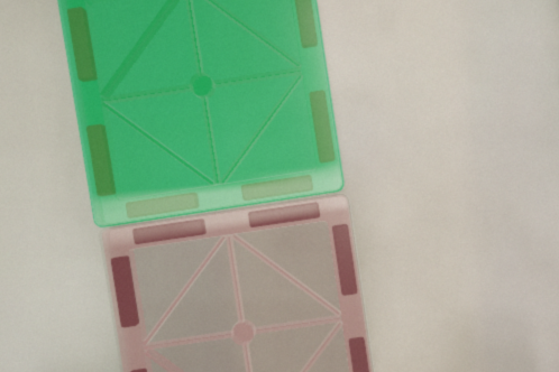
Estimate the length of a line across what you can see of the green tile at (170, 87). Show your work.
True span ≈ 7.4 cm
Endpoints: (74, 102), (326, 63)
Apparent span = √((326 − 74)² + (102 − 63)²) = 255 px
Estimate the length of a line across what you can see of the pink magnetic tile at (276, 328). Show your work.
True span ≈ 7.4 cm
Endpoints: (117, 351), (367, 315)
Apparent span = √((367 − 117)² + (351 − 315)²) = 253 px
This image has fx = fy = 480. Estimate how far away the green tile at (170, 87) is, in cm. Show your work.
Depth = focal length × true span / apparent span = 480 × 7.4 / 255 = 13.9 cm
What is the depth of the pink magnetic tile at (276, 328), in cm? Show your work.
Depth = focal length × true span / apparent span = 480 × 7.4 / 253 = 14.0 cm
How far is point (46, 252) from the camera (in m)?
0.146
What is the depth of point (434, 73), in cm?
14.5
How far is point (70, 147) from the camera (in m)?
0.146
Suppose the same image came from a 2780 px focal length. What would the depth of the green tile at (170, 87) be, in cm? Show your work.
Depth = focal length × true span / apparent span = 2780 × 7.4 / 255 = 80.7 cm
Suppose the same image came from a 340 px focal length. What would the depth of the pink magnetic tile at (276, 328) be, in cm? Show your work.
Depth = focal length × true span / apparent span = 340 × 7.4 / 253 = 9.9 cm
